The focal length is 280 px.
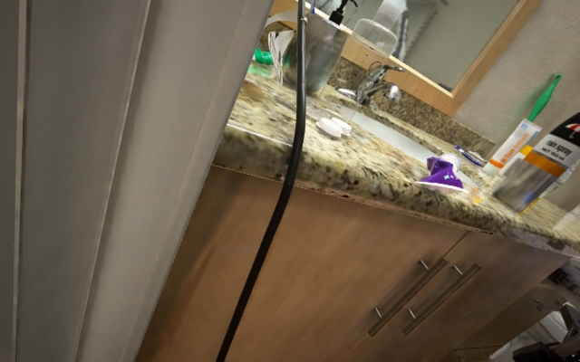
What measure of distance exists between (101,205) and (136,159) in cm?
3.1

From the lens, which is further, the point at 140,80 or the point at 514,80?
the point at 514,80

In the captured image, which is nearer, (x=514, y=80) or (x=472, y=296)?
(x=472, y=296)

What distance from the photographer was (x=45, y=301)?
17.9 cm

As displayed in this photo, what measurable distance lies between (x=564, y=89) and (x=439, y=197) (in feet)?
4.074

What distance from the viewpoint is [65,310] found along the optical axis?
188 millimetres

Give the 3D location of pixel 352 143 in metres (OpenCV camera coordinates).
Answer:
(0.074, -0.045, 0.330)

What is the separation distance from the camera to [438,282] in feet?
1.693

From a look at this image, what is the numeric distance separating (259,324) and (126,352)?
22.2cm

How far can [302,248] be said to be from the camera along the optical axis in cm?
35.3

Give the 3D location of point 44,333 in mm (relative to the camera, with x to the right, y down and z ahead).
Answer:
(-172, 107, 195)

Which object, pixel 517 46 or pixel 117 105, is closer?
pixel 117 105

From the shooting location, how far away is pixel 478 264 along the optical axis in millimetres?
457

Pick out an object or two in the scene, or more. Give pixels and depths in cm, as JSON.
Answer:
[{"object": "spray bottle", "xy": [532, 185], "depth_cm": 44.4}, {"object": "brown wooden furniture", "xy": [538, 300], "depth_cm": 73.1}, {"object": "purple toothpaste tube", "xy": [447, 176], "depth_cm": 29.5}, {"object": "white tube", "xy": [517, 145], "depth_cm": 71.8}, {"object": "clear bottle", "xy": [372, 56], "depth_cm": 34.8}, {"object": "power cord", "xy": [302, 55], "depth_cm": 25.9}]

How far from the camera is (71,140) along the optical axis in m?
0.128

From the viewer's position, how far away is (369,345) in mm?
602

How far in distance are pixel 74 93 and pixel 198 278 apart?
26.4cm

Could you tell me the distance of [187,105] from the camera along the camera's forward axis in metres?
0.142
